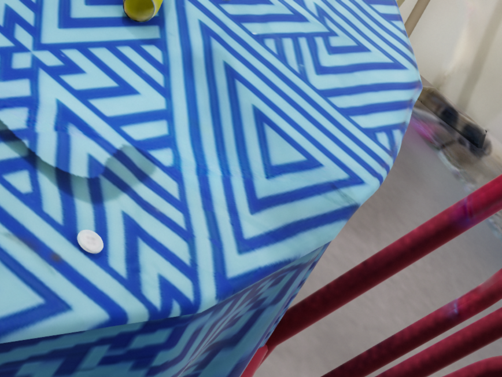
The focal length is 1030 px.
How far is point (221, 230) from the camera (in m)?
0.493
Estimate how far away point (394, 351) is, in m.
0.757
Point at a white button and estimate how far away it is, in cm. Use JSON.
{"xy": [89, 242], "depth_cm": 43.2}
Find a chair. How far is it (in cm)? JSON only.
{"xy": [465, 306], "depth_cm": 72.0}
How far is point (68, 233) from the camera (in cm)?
43.2
